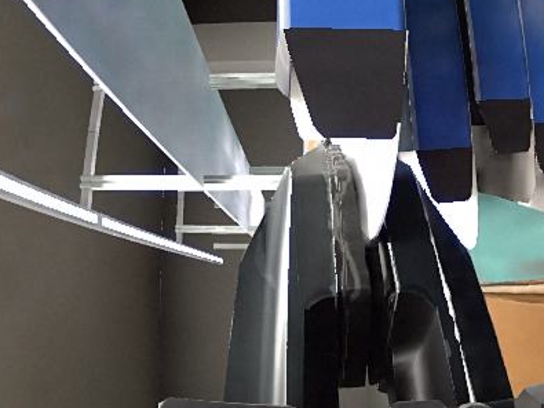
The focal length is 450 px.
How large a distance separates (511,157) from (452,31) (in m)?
0.041

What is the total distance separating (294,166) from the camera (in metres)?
0.081

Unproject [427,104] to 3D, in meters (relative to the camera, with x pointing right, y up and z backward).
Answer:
(0.039, 0.025, -0.107)

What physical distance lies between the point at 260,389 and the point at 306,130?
0.107m

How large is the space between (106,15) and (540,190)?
666mm

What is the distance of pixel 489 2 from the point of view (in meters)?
0.098

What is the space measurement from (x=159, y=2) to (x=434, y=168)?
90.7 cm

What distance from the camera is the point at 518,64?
9.9 centimetres

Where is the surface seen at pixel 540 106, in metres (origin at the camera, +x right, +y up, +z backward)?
(0.071, 0.025, -0.102)

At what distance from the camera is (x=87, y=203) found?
1393 millimetres

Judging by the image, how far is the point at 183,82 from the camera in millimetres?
1113

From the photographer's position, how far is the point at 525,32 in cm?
10.0

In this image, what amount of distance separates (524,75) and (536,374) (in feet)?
2.104

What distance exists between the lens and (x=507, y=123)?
102mm

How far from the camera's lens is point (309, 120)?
0.481 feet

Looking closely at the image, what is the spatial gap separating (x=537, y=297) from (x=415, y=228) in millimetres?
658

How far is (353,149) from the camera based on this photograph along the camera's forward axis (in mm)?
91

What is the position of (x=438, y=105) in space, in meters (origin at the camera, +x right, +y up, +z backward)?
(0.042, 0.025, -0.107)
